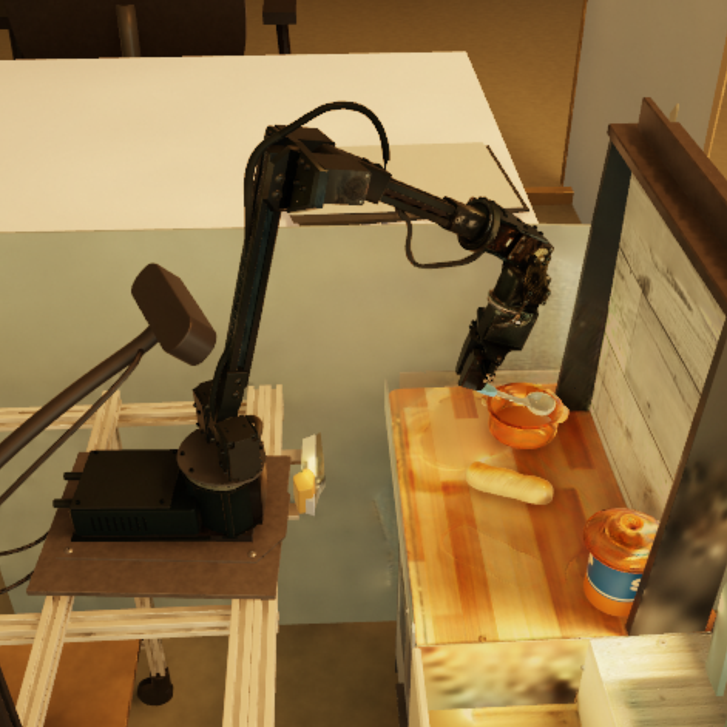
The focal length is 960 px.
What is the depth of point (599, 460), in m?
1.104
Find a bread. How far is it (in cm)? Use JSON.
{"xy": [519, 482], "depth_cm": 104.1}
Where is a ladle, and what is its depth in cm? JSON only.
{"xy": [542, 408], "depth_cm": 109.3}
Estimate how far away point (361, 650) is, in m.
1.542
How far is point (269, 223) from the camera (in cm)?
78.8
